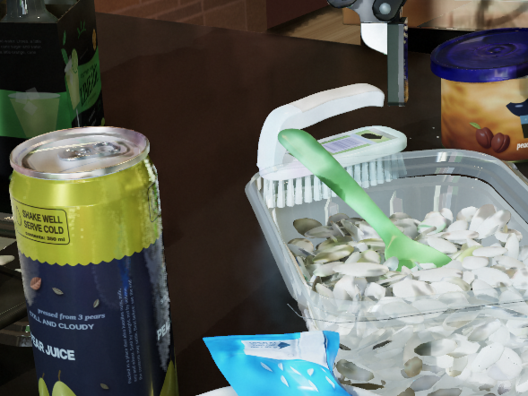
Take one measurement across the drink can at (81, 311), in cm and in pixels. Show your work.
Actual size ≈ 5.6 cm
Opposite edges: (28, 319), (169, 298)
Apparent size = sqrt((169 - 28)^2 + (319 - 298)^2) = 143 px
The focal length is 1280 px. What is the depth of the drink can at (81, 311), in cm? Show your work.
Depth = focal length * actual size / apparent size = 1280 * 5.6 / 143 = 50.1 cm
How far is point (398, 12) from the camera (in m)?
0.562
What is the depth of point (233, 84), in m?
1.068
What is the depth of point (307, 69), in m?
1.098
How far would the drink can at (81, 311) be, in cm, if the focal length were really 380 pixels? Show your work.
Depth = focal length * actual size / apparent size = 380 * 5.6 / 143 = 14.9 cm
